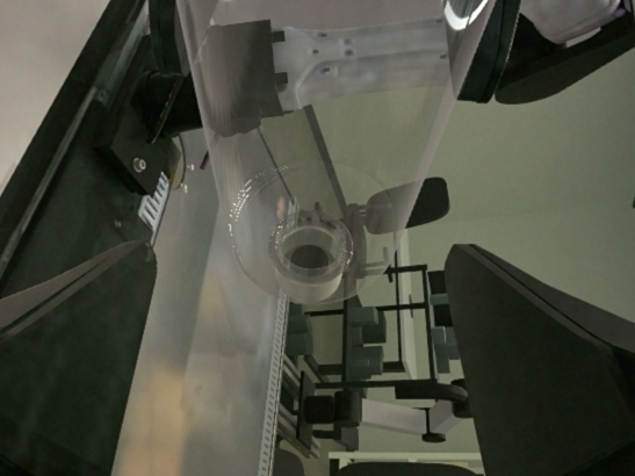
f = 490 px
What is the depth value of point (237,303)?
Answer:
Around 27.6 inches.
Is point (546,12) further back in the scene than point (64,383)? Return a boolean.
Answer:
True
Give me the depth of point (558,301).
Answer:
Around 3.8 inches.
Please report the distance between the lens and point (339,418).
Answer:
Around 35.4 inches.
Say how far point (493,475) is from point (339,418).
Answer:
Around 32.7 inches.
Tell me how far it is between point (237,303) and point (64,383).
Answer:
Around 24.3 inches.
